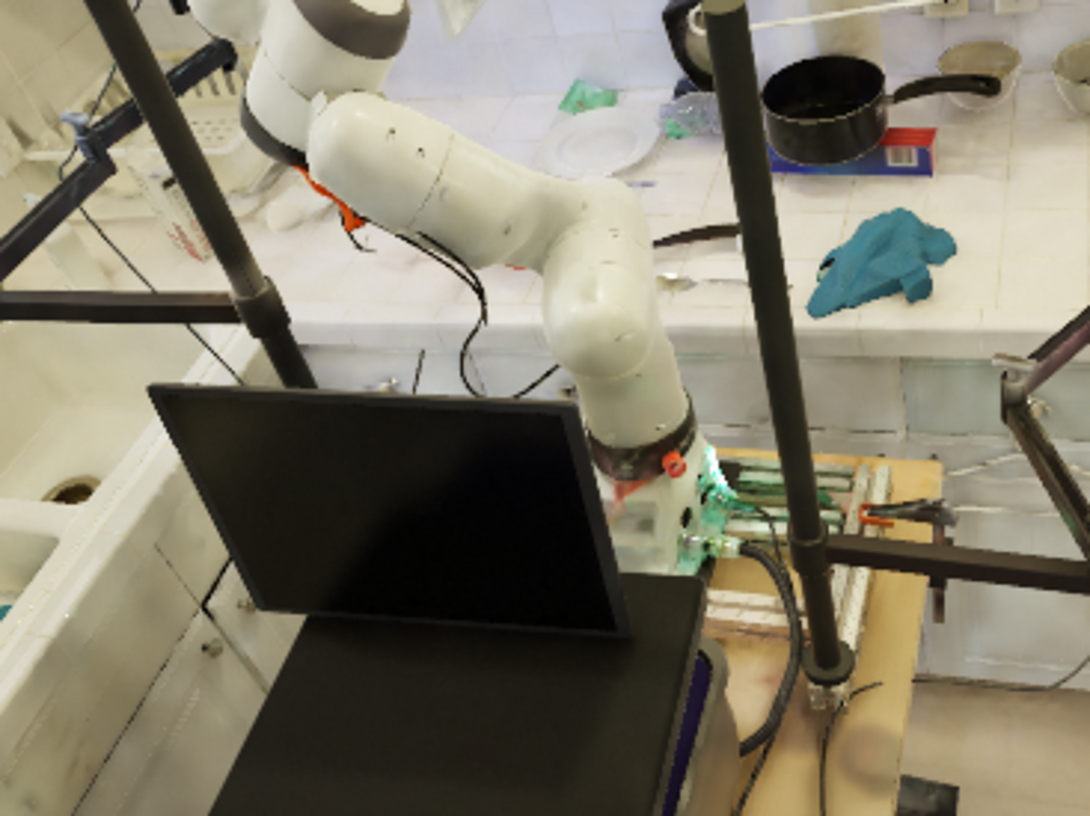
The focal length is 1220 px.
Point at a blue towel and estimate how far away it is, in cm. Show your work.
Pixel: (880, 259)
Edge pixels: (817, 270), (956, 248)
Size in the image = √((956 - 817)² + (270 - 248)²) = 141 px
Actual size ≈ 19.0 cm
Distance = focal length · actual size / size in the image = 1220 · 19.0 / 141 = 164.4 cm
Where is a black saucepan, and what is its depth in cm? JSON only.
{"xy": [821, 108], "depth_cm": 191.6}
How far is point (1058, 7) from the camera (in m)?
1.888
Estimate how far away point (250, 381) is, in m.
1.834
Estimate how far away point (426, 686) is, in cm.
106.1
